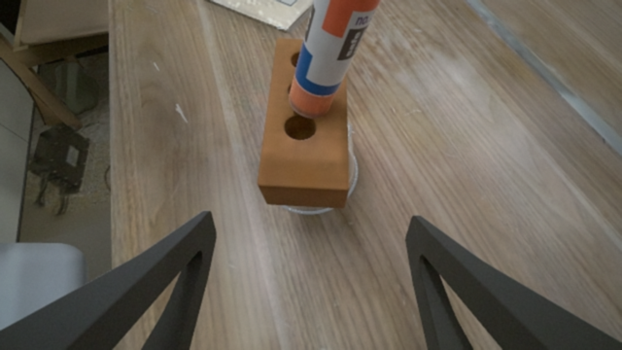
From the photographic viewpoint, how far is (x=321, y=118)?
17.2cm

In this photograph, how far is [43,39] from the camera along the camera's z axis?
3.057 feet

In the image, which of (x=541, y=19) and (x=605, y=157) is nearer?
(x=605, y=157)

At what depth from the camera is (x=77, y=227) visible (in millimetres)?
1105

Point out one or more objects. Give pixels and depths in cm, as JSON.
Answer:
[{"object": "orange glue stick", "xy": [336, 53], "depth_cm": 12.7}]

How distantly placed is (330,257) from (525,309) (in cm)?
17.0

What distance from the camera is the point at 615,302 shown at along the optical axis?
0.692ft

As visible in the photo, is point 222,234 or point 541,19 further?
point 541,19

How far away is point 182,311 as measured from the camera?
0.091 metres

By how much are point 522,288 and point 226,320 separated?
18.9 centimetres

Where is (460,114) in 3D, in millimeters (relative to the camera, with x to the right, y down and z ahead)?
(155, -63, 291)

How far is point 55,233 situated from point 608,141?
154.4 cm

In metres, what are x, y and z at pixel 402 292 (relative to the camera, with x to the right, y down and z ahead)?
(0.069, 0.088, 0.211)

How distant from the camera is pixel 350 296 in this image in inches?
8.22

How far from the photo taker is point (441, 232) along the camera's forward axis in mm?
92

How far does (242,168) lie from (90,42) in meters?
1.158

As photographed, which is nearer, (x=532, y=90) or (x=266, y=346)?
(x=266, y=346)

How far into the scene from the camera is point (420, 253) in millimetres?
99
